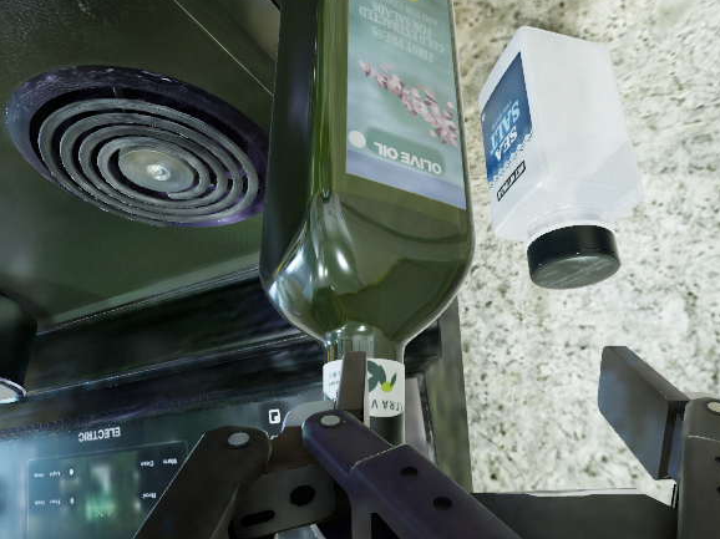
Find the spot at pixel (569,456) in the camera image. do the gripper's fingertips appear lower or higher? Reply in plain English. In the camera image, the gripper's fingertips appear higher than the spot at pixel (569,456).
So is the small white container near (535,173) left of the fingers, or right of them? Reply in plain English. Right!
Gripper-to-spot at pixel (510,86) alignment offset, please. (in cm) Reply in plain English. Go 5.6 centimetres right and 10.3 centimetres up.
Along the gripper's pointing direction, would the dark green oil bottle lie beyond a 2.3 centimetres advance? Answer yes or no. Yes.
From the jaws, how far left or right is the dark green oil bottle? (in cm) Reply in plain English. It's 3.5 centimetres left.
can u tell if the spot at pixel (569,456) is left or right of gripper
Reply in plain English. I'd say right.
